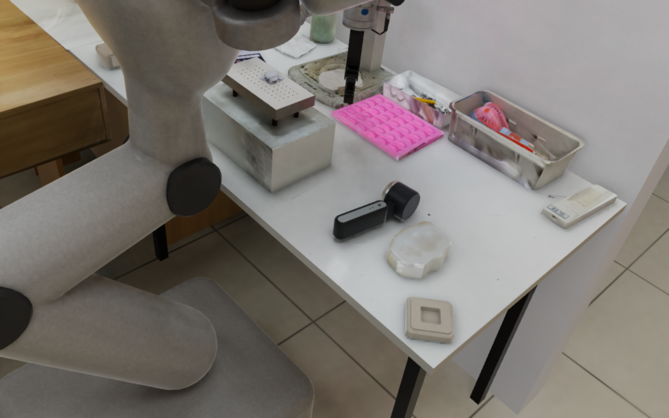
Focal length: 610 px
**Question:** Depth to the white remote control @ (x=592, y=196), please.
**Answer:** 116.3 cm.

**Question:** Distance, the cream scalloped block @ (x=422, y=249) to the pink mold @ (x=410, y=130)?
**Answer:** 38.6 cm.

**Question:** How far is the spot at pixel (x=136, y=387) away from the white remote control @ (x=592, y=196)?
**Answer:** 102.2 cm.

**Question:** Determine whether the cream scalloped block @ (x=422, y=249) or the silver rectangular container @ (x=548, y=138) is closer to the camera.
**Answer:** The cream scalloped block.

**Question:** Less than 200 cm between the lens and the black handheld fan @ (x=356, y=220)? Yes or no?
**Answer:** Yes.

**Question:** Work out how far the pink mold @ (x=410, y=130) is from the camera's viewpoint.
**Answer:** 128.9 cm.

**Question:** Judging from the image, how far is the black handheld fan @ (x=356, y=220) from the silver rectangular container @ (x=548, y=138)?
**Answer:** 49.6 cm.

